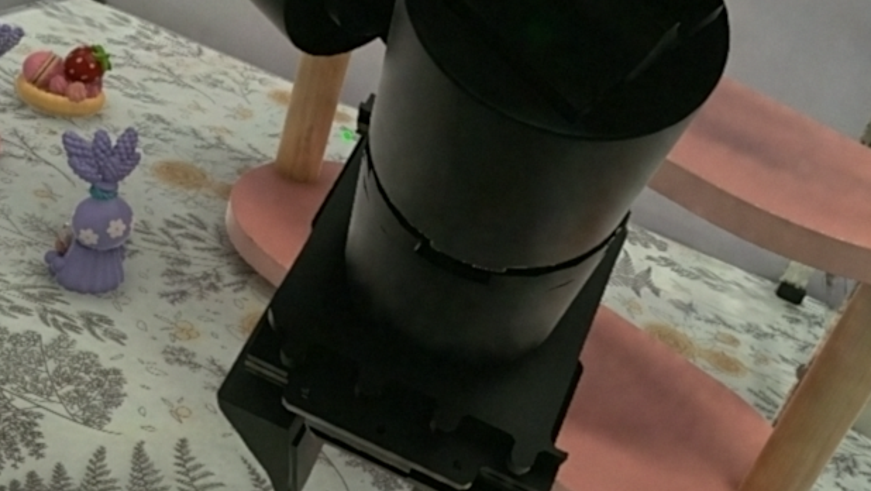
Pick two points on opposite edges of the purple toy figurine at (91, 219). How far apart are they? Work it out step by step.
Real span ≈ 9.0 cm
Opposite edges: (81, 293), (104, 129)
Apparent span = √((104 − 81)² + (293 − 129)²) = 166 px
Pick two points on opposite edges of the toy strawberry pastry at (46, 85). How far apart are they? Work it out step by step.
Real span ≈ 5.9 cm
Opposite edges: (16, 89), (102, 79)
Apparent span = √((102 − 16)² + (89 − 79)²) = 87 px
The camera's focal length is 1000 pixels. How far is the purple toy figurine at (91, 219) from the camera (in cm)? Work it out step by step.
Distance = focal length × real span ÷ apparent span = 1000 × 9.0 ÷ 166 = 54.2 cm
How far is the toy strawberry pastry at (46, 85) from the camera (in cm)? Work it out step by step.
Distance = focal length × real span ÷ apparent span = 1000 × 5.9 ÷ 87 = 67.8 cm
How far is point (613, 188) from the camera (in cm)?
17.3
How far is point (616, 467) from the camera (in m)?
0.503
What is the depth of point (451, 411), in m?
0.241
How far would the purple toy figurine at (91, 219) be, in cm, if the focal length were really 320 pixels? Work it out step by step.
Distance = focal length × real span ÷ apparent span = 320 × 9.0 ÷ 166 = 17.3 cm
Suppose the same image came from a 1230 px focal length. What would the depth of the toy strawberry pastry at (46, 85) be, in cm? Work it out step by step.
Distance = focal length × real span ÷ apparent span = 1230 × 5.9 ÷ 87 = 83.4 cm
